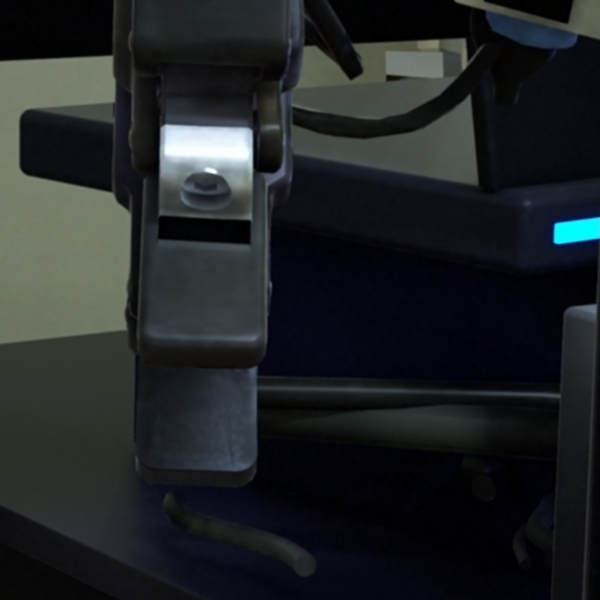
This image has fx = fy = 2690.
Prompt: What's the camera's distance to the spot at pixel (101, 522)? (Unit: inches)
Response: 40.9 inches

Prompt: Distance of the spot at pixel (163, 363) from camera < 10 inches? Answer yes or no.
Response: No

Prompt: So how far away from us is the spot at pixel (125, 193) in this picture? (Unit: inches)
Response: 20.5 inches

Prompt: Can you tell how far the spot at pixel (273, 428) is from the camera? (Unit: inches)
Response: 38.0 inches

Prompt: Tell me the distance between the spot at pixel (163, 363) and the spot at pixel (550, 75). (Unit: inches)
Response: 19.1 inches

Prompt: Going by depth from the camera, is the spot at pixel (35, 11) the nearer one relative to the spot at pixel (145, 401)? Answer yes or no.
Response: No

Prompt: What distance separates the spot at pixel (550, 75) from the camera? (Unit: inches)
Response: 36.2 inches

Prompt: The spot at pixel (125, 193) and the spot at pixel (273, 428): distance? (Unit: inches)
Response: 17.7 inches

